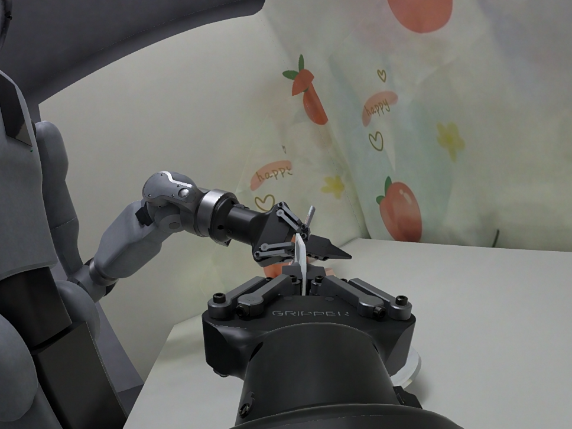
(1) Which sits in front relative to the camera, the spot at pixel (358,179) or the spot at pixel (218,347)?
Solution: the spot at pixel (218,347)
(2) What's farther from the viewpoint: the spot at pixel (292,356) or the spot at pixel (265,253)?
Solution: the spot at pixel (265,253)
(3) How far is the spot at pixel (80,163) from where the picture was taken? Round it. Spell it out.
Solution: seventy-three centimetres
